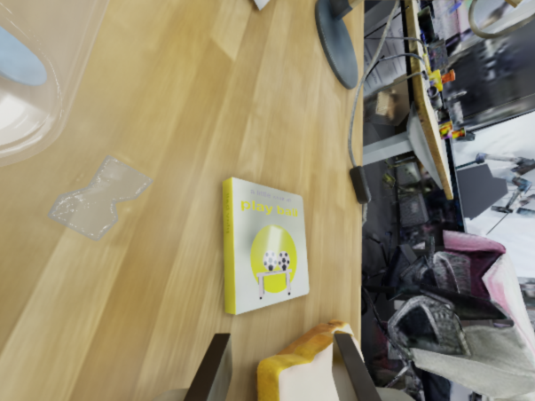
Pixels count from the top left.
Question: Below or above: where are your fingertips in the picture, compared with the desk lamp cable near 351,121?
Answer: Below.

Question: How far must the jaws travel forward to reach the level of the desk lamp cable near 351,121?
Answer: About 28.8 cm.

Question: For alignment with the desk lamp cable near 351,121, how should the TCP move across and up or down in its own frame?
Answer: Right 11.9 cm / up 19.3 cm.

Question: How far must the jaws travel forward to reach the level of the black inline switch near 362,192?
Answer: About 27.2 cm.

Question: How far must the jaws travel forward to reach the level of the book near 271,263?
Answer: About 8.4 cm.

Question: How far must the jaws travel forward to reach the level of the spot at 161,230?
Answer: About 4.0 cm.

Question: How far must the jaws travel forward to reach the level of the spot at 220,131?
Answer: About 9.4 cm.

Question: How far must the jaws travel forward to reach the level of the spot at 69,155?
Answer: About 1.8 cm.

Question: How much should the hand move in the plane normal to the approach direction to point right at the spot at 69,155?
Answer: Left 10.5 cm / up 9.2 cm.

